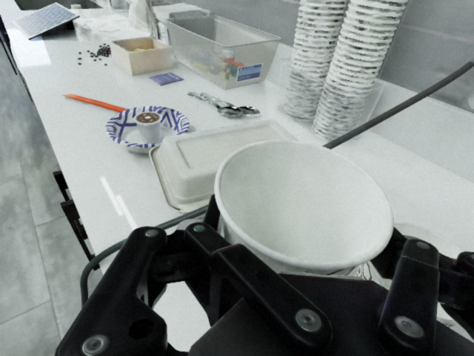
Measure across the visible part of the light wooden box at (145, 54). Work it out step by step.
Physical size ≈ 18.4 cm
Edges: (113, 59), (174, 51)
Apparent size = sqrt((174 - 113)^2 + (59 - 51)^2) = 62 px
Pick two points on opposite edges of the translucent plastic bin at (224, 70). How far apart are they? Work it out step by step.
Physical size ≈ 32.9 cm
Edges: (169, 34), (269, 68)
Apparent size = sqrt((269 - 169)^2 + (68 - 34)^2) = 106 px
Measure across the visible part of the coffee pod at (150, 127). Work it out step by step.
Physical size ≈ 4.0 cm
Edges: (137, 127), (160, 127)
Apparent size = 160 - 137 = 23 px
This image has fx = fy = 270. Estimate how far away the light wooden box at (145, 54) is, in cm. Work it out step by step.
Distance from the camera = focal length * physical size / apparent size = 270 * 18.4 / 62 = 80.1 cm
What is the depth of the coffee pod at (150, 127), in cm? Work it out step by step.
Distance from the camera = focal length * physical size / apparent size = 270 * 4.0 / 23 = 47.0 cm
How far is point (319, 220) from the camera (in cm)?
18.4
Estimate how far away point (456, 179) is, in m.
0.50
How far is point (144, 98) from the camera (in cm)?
66.3
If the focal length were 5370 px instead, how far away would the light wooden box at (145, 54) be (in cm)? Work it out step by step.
Distance from the camera = focal length * physical size / apparent size = 5370 * 18.4 / 62 = 1593.7 cm
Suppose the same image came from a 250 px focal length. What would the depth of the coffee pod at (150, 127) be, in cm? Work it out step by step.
Distance from the camera = focal length * physical size / apparent size = 250 * 4.0 / 23 = 43.5 cm
